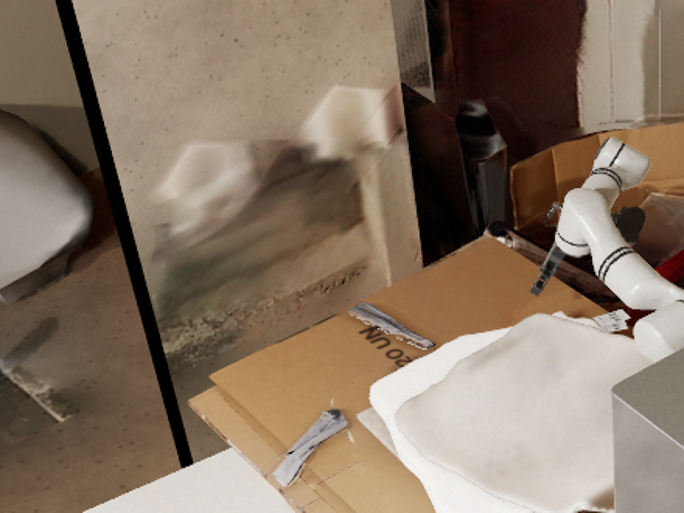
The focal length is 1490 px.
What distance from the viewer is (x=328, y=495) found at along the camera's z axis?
2.689 metres

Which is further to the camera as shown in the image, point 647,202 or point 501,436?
point 647,202

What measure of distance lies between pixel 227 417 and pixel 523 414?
592 millimetres

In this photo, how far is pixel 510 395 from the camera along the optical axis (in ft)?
8.903

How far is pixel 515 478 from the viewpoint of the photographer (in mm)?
2542

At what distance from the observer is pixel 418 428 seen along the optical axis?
2672 mm

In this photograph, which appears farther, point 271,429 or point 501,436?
point 271,429

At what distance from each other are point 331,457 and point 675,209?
5.193 feet

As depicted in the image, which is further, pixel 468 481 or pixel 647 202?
pixel 647 202

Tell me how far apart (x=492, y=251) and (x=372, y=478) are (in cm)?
71.6

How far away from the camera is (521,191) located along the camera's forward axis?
13.309ft

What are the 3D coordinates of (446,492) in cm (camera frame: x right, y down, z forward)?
(17.9, 40.3, 255.1)

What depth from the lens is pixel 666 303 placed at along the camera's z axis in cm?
238.3

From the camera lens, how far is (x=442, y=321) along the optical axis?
9.997ft

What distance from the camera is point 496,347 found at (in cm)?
282.9

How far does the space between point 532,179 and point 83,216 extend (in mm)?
1304

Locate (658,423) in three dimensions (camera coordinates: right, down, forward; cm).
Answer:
(42.1, 22.3, 200.7)
